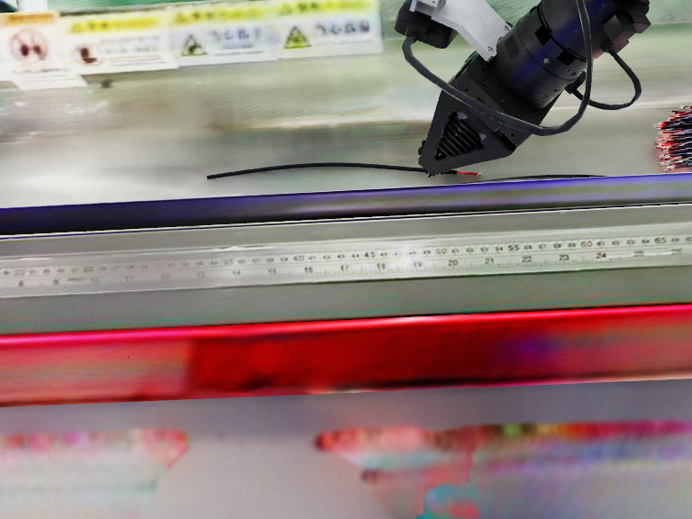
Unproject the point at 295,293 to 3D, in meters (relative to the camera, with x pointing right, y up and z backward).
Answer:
(-0.035, -0.024, -1.392)

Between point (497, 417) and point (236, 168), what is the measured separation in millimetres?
289

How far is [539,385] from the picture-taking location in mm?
1413

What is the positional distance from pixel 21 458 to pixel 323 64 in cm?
42.5

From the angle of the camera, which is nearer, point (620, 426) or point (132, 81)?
point (620, 426)

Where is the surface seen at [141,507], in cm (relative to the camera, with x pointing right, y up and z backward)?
(-15.1, -18.3, -146.5)

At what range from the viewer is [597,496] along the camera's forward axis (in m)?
1.440

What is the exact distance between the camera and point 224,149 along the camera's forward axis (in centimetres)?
157.0

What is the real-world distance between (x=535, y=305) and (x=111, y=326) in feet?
0.974

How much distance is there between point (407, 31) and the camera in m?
1.408

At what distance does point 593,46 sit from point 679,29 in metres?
0.293

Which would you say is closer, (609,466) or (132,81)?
(609,466)

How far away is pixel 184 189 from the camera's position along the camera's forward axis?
4.930ft

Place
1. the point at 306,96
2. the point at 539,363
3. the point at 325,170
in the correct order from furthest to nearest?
1. the point at 306,96
2. the point at 325,170
3. the point at 539,363

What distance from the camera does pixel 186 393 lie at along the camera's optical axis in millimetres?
1408

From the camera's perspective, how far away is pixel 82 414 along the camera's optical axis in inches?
56.77

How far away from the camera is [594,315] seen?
1367mm

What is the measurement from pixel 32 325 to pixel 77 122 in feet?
0.905

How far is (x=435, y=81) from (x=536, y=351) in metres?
0.201

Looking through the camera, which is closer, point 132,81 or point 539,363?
point 539,363

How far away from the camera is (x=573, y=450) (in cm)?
142.9

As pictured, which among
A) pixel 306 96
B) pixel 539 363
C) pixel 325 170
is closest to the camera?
pixel 539 363

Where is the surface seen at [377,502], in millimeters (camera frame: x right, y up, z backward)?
(23, -177, -1452)
